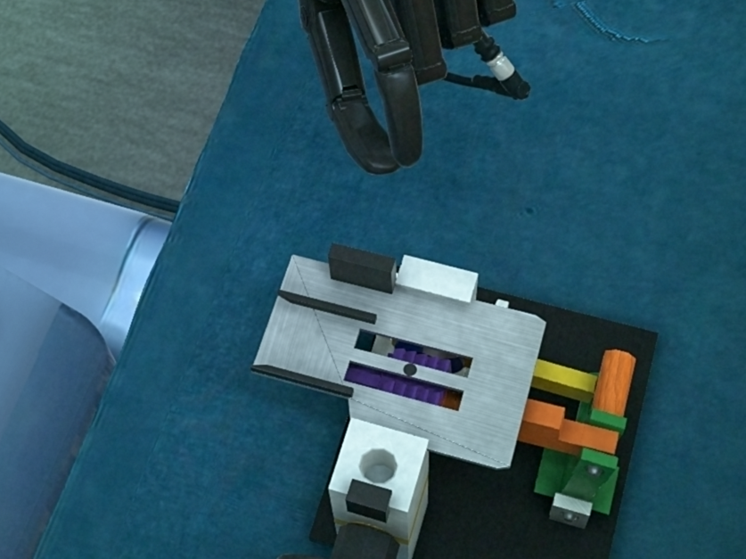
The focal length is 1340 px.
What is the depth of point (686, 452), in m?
0.77
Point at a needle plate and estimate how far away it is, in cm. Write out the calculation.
Position in the image: (303, 348)
Opposite edges: (276, 299), (526, 401)
Apparent span = sqrt((526 - 276)^2 + (401 - 299)^2) = 270 px
True span ≈ 13.9 cm
Depth = focal length * true span / apparent span = 1340 * 13.9 / 270 = 69.0 cm
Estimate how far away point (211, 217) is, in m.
0.86
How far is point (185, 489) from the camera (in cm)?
77.9
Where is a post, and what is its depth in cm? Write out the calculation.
Position in the image: (415, 272)
Opposite edges: (399, 270), (476, 290)
Apparent span = sqrt((476 - 399)^2 + (290 - 270)^2) = 80 px
True span ≈ 4.2 cm
Depth = focal length * true span / apparent span = 1340 * 4.2 / 80 = 70.3 cm
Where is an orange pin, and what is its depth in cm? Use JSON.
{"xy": [620, 361], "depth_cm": 69.9}
